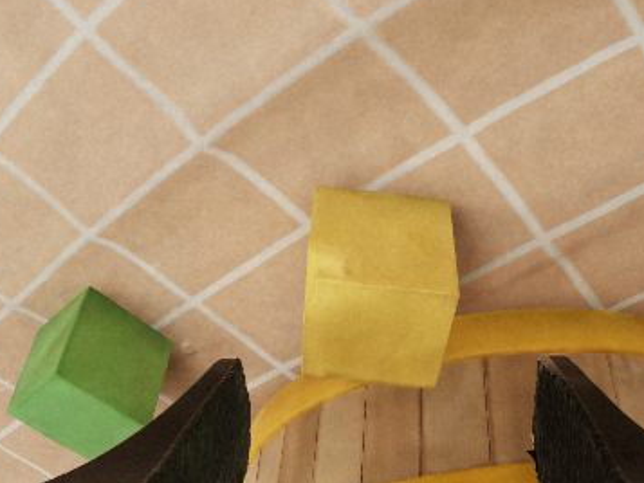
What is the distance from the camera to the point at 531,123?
0.161 metres

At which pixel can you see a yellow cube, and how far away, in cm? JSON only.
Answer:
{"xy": [363, 334], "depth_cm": 16.3}

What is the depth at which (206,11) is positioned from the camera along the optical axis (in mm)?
147

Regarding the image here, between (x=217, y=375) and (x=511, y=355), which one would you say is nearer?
(x=217, y=375)

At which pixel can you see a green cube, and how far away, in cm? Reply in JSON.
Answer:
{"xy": [94, 364], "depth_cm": 19.7}

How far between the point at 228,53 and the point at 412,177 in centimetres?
5.5

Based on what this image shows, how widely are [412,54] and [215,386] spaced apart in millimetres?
80

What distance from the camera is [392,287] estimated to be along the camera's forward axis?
15.3cm

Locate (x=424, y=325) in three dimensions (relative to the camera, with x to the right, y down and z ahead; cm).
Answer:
(2.3, 1.9, 16.0)

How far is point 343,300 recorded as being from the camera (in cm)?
15.8

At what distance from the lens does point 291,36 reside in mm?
148

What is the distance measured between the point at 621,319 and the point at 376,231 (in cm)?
8.5

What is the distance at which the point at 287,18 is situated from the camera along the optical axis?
146 millimetres

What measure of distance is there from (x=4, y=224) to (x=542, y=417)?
0.504 ft

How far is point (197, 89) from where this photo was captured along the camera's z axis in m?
0.160

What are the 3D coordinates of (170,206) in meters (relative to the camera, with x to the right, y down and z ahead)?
(-0.040, -0.010, 0.186)

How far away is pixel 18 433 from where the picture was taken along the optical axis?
0.903 feet

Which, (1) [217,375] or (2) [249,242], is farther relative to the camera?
(2) [249,242]
